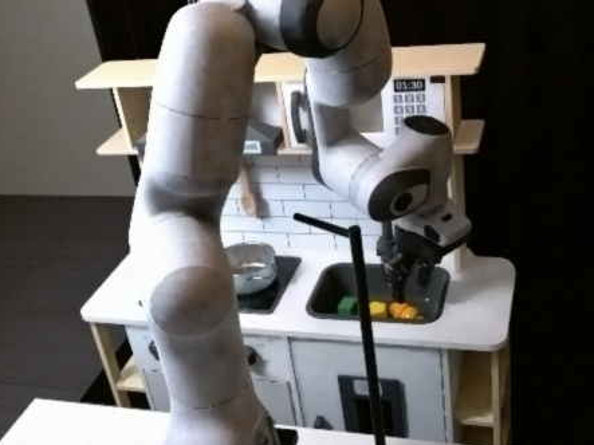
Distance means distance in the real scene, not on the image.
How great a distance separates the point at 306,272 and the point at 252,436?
0.542 meters

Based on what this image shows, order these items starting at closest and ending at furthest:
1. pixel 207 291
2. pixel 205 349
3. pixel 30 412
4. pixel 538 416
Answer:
pixel 207 291 → pixel 205 349 → pixel 30 412 → pixel 538 416

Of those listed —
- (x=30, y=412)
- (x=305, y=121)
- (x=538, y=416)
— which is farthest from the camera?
(x=538, y=416)

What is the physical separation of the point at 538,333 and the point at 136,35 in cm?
138.1

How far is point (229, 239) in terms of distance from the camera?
168.2 cm

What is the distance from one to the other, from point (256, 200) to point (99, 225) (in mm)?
1645

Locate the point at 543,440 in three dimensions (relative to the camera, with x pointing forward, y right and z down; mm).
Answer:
(1823, 559, 494)

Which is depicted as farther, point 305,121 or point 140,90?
point 140,90

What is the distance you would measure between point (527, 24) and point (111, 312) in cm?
122.9

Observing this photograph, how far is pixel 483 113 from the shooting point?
7.108 ft

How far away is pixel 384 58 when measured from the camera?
3.316ft

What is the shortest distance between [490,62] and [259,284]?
99.4 cm

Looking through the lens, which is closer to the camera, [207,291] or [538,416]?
[207,291]

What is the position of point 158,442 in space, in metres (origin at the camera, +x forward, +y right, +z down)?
(1.365, -0.235, 0.375)

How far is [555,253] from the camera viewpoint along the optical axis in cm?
232.5

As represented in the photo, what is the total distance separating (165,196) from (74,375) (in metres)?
1.505

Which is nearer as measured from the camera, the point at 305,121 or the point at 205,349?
the point at 205,349

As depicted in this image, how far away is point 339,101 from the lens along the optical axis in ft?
3.413

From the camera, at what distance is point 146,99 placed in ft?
5.153

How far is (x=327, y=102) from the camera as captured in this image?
3.489ft

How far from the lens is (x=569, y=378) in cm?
198.9

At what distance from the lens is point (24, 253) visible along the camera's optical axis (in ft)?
9.829

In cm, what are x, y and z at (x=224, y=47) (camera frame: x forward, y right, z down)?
(83.7, -7.5, -18.0)
